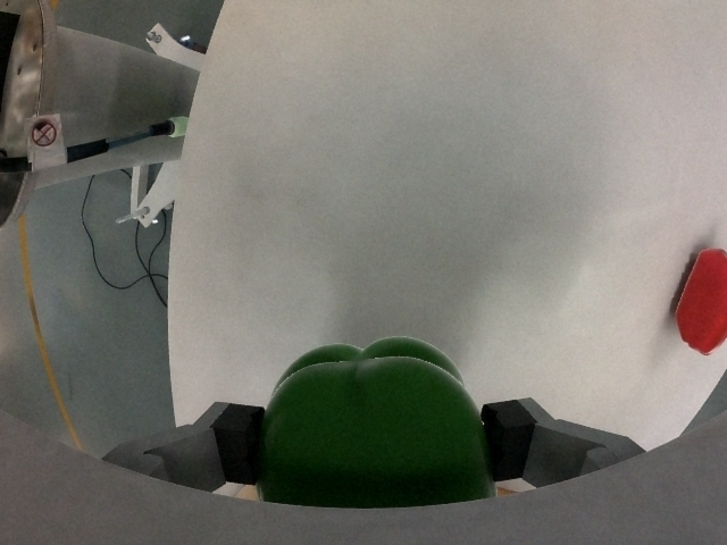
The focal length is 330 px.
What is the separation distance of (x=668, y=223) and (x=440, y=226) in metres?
0.17

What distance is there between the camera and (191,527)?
2.7 centimetres

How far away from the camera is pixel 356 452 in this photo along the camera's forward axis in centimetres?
6.3

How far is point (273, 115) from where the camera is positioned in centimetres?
13.9

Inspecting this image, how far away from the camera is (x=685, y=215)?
15.1 cm

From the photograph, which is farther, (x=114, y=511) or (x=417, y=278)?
(x=417, y=278)

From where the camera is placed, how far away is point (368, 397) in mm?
68

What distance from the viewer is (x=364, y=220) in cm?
15.8

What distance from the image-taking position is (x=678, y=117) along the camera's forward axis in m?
0.13

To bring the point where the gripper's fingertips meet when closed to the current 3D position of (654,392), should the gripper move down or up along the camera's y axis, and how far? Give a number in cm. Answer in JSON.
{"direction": "down", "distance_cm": 7.3}

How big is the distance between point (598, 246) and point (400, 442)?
0.18 metres

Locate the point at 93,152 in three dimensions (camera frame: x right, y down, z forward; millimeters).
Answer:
(-223, -99, 191)

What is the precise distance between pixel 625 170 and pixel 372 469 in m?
0.20

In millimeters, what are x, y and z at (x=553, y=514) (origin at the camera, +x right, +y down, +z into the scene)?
(24, 30, 28)

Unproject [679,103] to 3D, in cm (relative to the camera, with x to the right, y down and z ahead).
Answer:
(21.3, -11.4, 12.3)

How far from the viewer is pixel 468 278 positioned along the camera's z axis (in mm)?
169

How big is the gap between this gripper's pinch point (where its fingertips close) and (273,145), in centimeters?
12.9

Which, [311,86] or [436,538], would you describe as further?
[311,86]

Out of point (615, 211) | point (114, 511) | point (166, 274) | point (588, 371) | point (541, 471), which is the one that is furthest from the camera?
point (166, 274)

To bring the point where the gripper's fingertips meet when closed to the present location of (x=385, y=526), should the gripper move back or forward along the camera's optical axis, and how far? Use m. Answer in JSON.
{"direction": "back", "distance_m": 0.055}

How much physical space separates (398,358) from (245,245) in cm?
11.6

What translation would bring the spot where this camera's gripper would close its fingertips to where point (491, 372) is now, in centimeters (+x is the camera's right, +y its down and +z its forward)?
(8.0, 2.0, 10.7)

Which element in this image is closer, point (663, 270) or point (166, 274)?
point (663, 270)

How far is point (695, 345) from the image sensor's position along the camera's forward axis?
5.65 inches

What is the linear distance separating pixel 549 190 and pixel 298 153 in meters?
0.13

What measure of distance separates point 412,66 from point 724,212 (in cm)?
28.4

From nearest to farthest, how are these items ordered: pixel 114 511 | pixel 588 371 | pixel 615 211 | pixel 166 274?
pixel 114 511, pixel 615 211, pixel 588 371, pixel 166 274
